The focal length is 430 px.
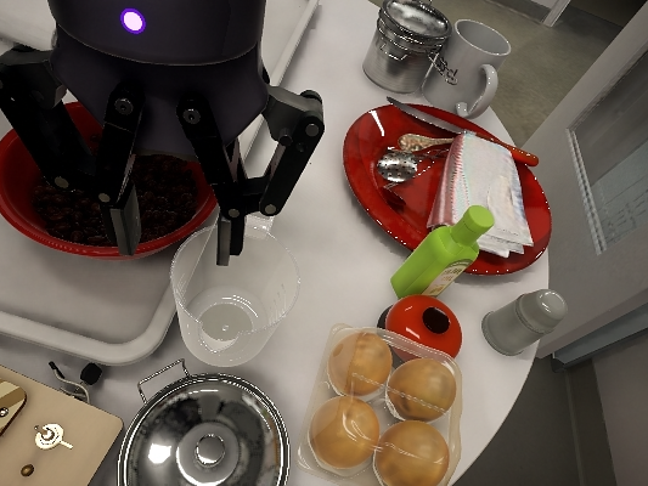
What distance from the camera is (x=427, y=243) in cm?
35.4

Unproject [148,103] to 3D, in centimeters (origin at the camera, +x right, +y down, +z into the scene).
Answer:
(-7.1, -5.7, 17.2)

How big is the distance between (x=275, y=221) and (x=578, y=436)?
1232 millimetres

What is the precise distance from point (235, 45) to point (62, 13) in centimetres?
5.3

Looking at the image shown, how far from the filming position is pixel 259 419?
268 millimetres

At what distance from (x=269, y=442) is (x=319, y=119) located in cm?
19.6

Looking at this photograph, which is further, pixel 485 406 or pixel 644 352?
pixel 644 352

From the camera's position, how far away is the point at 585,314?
3.781 feet

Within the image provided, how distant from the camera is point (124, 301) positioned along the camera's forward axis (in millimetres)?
325

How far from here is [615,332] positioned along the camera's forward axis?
1.163m

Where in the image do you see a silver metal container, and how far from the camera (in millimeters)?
(401, 40), 547 millimeters

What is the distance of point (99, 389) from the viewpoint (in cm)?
29.0

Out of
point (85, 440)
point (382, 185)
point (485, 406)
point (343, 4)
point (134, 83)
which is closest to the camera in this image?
point (134, 83)

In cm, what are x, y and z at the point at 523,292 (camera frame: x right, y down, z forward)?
(21.0, 5.2, 45.5)

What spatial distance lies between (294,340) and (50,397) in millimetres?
171

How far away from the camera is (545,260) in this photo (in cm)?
49.3

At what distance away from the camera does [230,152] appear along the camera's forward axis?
20.2 cm

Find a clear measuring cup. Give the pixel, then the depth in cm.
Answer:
(220,328), 33.7 cm

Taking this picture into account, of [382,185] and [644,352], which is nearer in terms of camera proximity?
[382,185]
